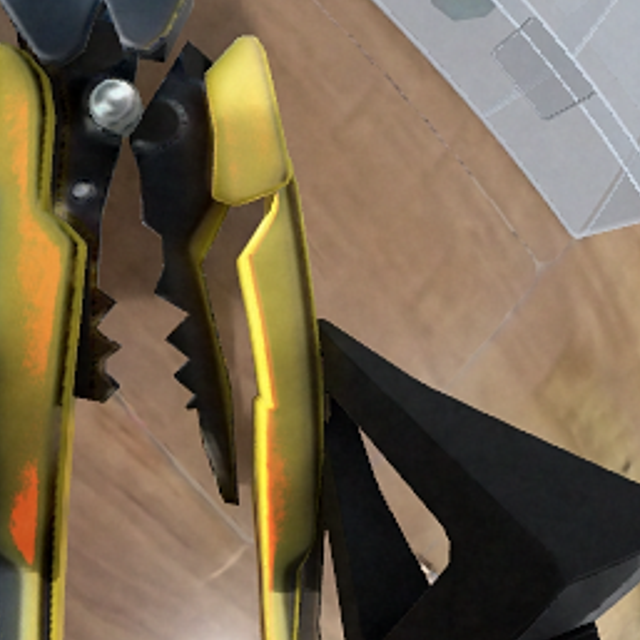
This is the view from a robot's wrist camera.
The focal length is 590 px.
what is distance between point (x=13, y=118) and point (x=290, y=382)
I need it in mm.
about 71mm

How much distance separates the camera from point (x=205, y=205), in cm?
about 10.6cm

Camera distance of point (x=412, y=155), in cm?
about 18.9cm

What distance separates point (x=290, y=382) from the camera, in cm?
about 10.8cm

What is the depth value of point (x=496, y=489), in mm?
about 63mm

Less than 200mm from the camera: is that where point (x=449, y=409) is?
yes

